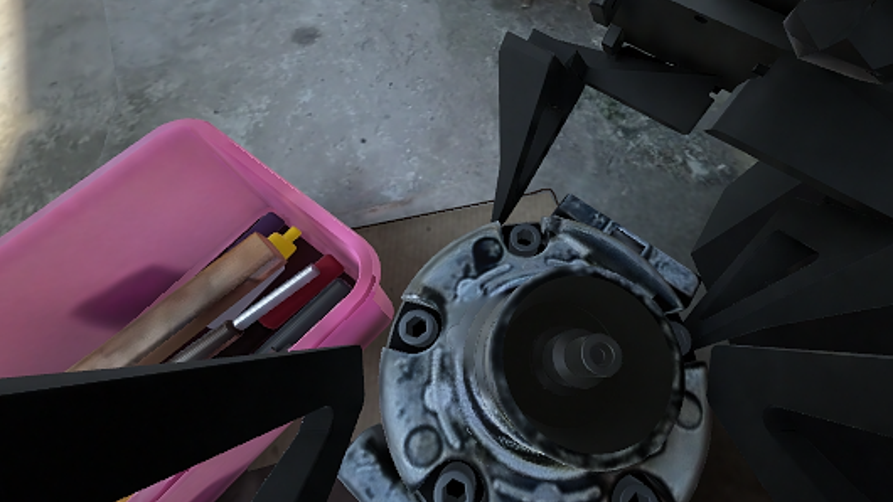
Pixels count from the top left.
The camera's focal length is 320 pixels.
How much should the claw move across and up or down to aim at the surface at x=443, y=459? Use inches.
1.0 inches to the left, 1.5 inches down
How far in front of the tool tip does the surface at x=2, y=299 sit along the tool axis, ignoring sideways offset? Use inches.
about 5.3 inches
Left or right of the gripper: the surface at x=2, y=299?
left
How far forward of the tool tip is the surface at x=443, y=459, along the tool axis? Use inches.
about 0.7 inches
